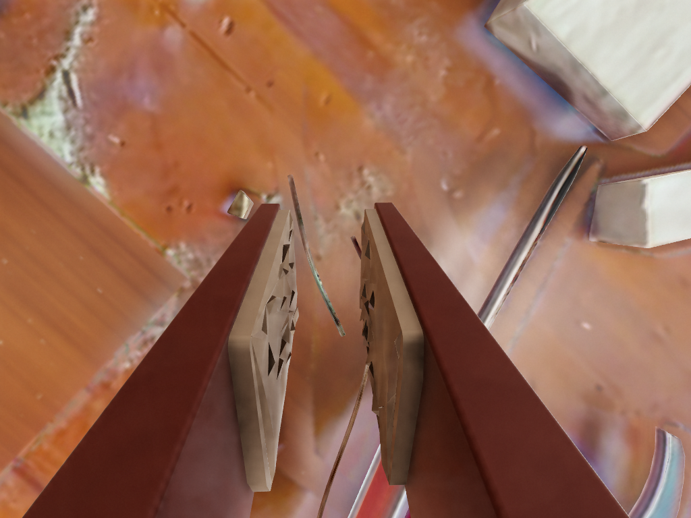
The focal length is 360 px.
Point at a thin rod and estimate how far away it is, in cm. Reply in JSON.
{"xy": [293, 194], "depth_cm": 9.9}
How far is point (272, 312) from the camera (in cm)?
4.2
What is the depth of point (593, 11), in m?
0.090
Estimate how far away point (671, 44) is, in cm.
9.1
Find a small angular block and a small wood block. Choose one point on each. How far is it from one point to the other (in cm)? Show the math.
Small angular block: at (241, 199), depth ≈ 9.7 cm
Small wood block: at (644, 199), depth ≈ 9.6 cm
Gap in the image plane ≈ 10.8 cm
Depth gap = 9.7 - 9.6 = 0.1 cm
Distance = √(gap in the image plane² + depth gap²) = √(10.8² + 0.1²) = 10.8 cm
